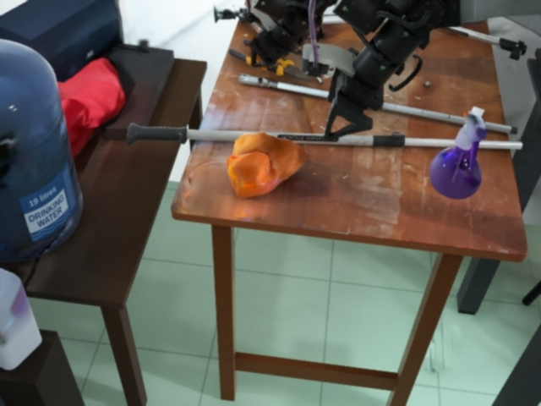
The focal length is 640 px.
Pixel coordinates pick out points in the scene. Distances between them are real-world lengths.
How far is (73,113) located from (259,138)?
61.3 cm

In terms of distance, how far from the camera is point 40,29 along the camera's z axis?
1587 millimetres

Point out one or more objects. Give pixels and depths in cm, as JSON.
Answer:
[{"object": "purple spray bottle", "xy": [447, 182], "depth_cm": 109.4}, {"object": "orange cloth", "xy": [255, 152], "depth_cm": 110.6}]

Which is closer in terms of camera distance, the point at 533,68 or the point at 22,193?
the point at 22,193

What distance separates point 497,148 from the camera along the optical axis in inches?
48.16

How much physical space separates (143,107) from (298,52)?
20.45 inches

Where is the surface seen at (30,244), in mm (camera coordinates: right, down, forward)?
(-490, 84, 1305)

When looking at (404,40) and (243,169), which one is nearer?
(404,40)

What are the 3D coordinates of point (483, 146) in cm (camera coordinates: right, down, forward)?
(40.6, -10.7, 121.9)

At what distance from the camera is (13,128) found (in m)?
1.109

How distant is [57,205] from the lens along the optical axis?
1289mm

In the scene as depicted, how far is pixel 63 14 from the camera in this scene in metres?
1.639

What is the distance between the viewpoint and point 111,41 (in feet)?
5.947

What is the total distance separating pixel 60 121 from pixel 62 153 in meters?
0.065

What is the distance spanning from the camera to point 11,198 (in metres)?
1.203

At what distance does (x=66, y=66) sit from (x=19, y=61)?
0.560m

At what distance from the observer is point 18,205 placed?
122.2 centimetres

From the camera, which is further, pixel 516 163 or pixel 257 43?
pixel 516 163
